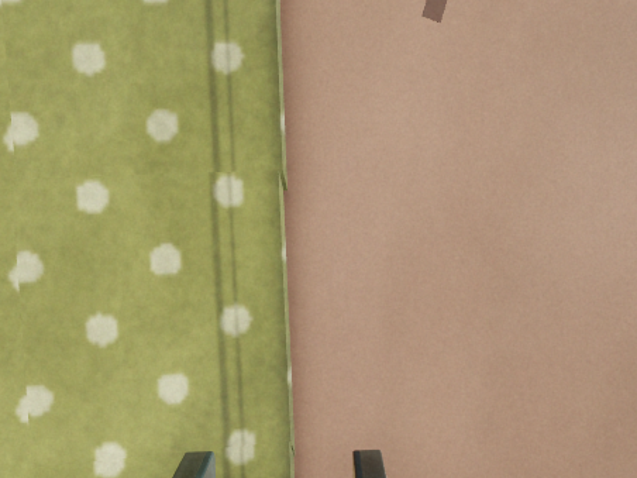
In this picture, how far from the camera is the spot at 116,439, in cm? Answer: 17.9 centimetres
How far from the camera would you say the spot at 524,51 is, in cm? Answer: 18.5 centimetres
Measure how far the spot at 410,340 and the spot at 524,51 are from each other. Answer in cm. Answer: 9.3 centimetres
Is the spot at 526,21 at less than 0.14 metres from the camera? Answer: no
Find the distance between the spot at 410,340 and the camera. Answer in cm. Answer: 19.1 centimetres
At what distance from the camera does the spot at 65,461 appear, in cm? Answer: 17.8 centimetres
